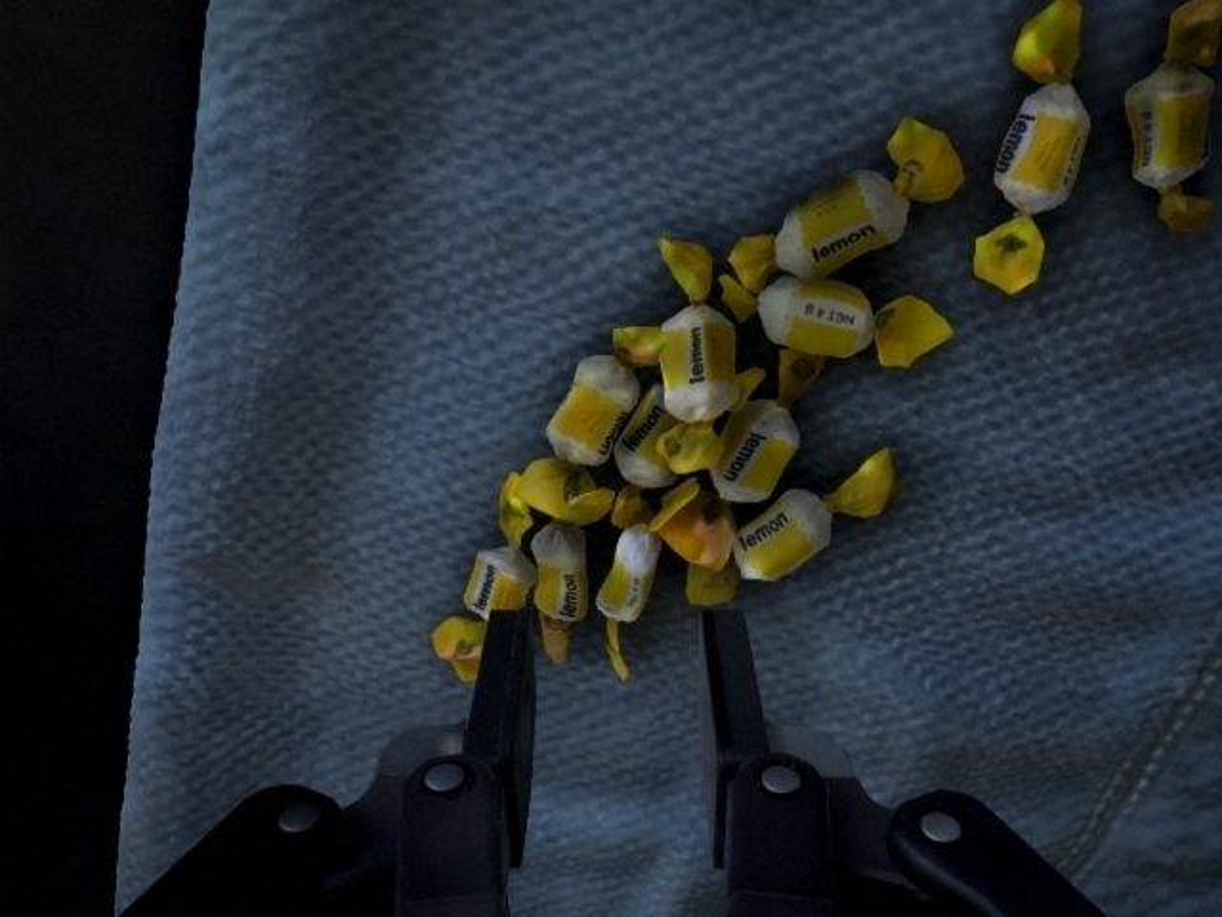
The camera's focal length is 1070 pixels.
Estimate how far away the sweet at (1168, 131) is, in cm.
21.1
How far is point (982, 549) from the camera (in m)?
0.270
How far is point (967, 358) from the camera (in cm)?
24.7
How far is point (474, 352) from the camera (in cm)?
24.9
